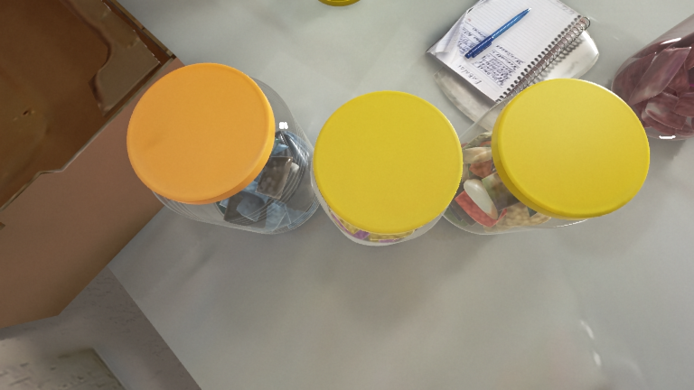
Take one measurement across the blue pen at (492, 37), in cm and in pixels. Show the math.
True size ≈ 12.6 cm
Edges: (466, 57), (529, 10)
Size in the image = √((529 - 466)² + (57 - 10)²) = 79 px
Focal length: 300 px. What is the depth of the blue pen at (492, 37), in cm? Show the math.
Distance = focal length · true size / size in the image = 300 · 12.6 / 79 = 47.8 cm
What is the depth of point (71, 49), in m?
0.496
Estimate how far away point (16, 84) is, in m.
0.488
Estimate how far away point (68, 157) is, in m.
0.458
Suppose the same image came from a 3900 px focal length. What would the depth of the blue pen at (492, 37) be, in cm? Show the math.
Distance = focal length · true size / size in the image = 3900 · 12.6 / 79 = 622.0 cm
